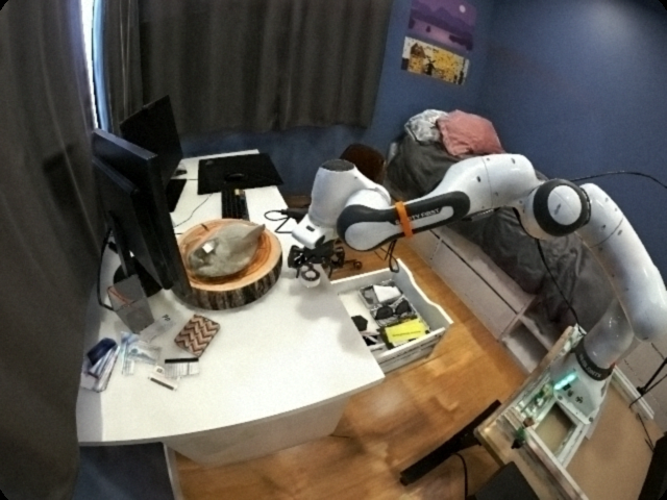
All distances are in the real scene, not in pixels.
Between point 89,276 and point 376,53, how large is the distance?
195.9 cm

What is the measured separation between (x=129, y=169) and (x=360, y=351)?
64.4cm

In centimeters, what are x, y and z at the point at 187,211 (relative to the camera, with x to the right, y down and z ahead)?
(-58.6, -15.2, 102.3)

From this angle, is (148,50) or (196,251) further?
(148,50)

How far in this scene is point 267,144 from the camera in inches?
68.59

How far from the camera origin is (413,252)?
7.346ft

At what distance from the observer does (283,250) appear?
0.906 metres

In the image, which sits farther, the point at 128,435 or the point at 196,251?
the point at 196,251

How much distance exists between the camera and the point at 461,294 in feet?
6.057

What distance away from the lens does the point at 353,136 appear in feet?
6.607

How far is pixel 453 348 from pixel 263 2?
2235 mm

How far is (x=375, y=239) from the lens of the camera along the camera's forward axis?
20.42 inches

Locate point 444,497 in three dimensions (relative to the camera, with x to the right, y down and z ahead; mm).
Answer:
(494, 1103, 849)

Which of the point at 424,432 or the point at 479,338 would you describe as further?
the point at 479,338

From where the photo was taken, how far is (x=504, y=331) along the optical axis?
59.71 inches

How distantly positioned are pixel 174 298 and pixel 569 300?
169.9 centimetres

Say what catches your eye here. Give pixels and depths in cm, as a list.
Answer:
- grey pen holder (130, 313): 53.9 cm
- grey pouch (241, 244): 72.4 cm
- card (95, 372): 45.6 cm
- sunglasses (402, 305): 90.9 cm
- black monitor (140, 223): 45.9 cm

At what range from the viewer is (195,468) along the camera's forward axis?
0.859 meters
